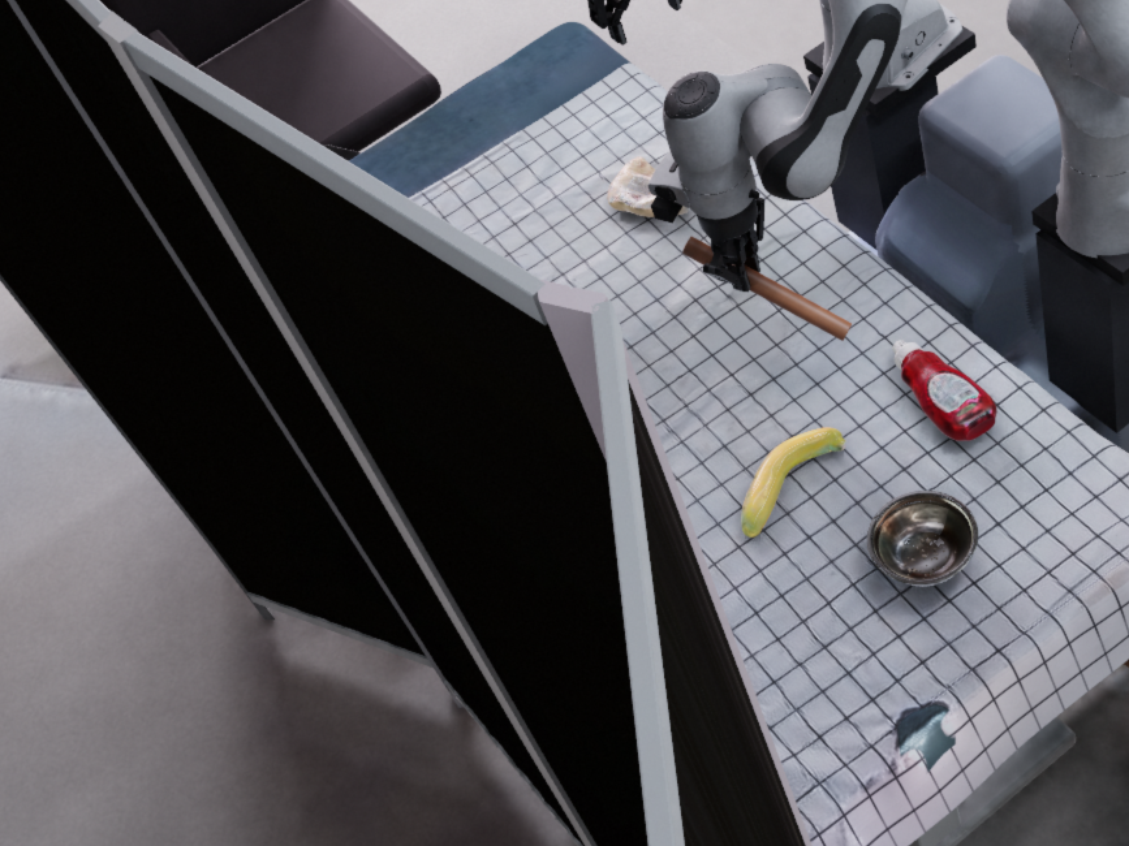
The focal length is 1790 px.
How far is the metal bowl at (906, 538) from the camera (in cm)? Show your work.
Physical size: about 13.2 cm
Edges: (867, 538), (977, 538)
Size in the image = 977 - 867 = 110 px
Distance = focal length * physical size / size in the image = 1790 * 13.2 / 110 = 214.8 cm
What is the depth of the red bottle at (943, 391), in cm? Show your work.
Physical size: about 14.9 cm
Edges: (907, 355), (985, 433)
Size in the image = sqrt((985 - 907)^2 + (433 - 355)^2) = 110 px
Distance = focal length * physical size / size in the image = 1790 * 14.9 / 110 = 242.5 cm
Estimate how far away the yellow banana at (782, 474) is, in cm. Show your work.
Physical size: about 16.7 cm
Edges: (741, 516), (830, 427)
Size in the image = sqrt((830 - 741)^2 + (516 - 427)^2) = 126 px
Distance = focal length * physical size / size in the image = 1790 * 16.7 / 126 = 237.2 cm
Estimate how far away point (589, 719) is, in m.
1.966
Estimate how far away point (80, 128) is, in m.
2.093
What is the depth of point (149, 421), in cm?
273.6
